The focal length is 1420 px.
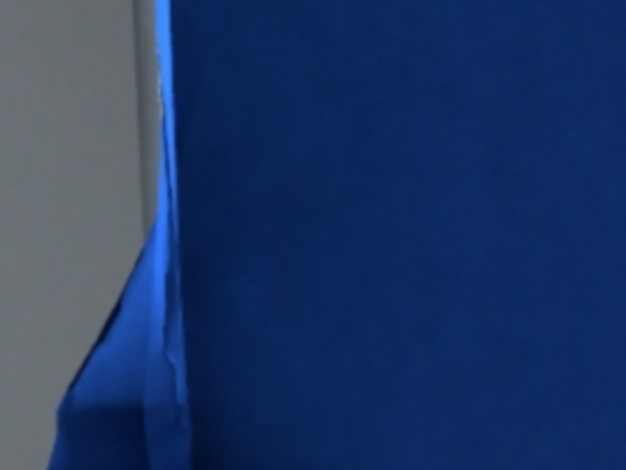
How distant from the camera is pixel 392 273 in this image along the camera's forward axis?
95 millimetres

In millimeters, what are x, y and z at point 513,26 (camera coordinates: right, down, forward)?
(13, -14, 98)

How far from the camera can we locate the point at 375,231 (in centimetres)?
9.3

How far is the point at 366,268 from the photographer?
9.3 centimetres

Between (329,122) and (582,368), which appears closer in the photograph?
(329,122)

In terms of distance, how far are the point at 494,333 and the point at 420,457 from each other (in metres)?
0.01

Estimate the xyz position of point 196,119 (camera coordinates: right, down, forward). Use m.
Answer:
(-0.007, -0.007, 0.080)

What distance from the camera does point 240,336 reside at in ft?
0.29

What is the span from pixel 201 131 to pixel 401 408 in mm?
28

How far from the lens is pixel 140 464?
0.250ft

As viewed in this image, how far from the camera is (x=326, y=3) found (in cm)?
8.5

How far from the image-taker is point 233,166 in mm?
83

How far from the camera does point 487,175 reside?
0.10 metres

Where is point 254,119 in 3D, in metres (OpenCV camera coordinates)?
(-0.003, -0.007, 0.083)

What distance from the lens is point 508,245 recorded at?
102 millimetres

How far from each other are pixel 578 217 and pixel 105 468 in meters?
0.05

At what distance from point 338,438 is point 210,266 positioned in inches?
0.67
